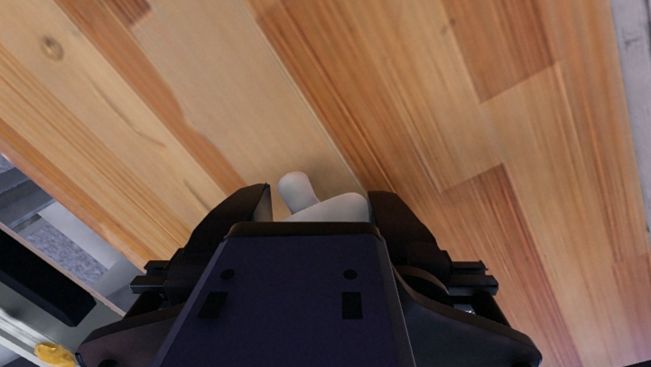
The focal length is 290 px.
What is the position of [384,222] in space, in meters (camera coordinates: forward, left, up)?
(0.091, -0.018, -0.013)

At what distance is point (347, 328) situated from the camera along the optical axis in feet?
0.108

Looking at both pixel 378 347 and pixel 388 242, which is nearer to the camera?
pixel 378 347

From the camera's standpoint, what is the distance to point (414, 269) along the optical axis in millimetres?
66

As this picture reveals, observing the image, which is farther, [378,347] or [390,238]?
[390,238]

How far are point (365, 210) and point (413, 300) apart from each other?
0.055 meters

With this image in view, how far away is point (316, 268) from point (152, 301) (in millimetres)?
61

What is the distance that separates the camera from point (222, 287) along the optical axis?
4.0cm

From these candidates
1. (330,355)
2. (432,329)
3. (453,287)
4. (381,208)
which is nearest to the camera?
(330,355)

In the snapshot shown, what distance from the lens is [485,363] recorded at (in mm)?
63

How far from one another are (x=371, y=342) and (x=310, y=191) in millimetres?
90

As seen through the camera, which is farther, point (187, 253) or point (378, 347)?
point (187, 253)

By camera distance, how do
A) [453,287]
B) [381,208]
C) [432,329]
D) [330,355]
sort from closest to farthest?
[330,355] → [432,329] → [453,287] → [381,208]

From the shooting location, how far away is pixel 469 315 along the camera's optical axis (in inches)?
2.40

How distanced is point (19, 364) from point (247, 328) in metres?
0.323

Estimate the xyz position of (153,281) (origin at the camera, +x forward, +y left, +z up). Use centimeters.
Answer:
(8.0, 4.7, -2.7)

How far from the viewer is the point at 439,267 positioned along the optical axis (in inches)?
2.85

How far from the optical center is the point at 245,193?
0.107 meters

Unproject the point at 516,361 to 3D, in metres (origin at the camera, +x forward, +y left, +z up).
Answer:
(0.063, -0.041, -0.039)

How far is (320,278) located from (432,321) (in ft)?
0.104

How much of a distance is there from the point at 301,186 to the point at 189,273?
2.15 inches

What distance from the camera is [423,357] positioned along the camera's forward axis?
6.3 cm

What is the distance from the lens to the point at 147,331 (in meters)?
0.061
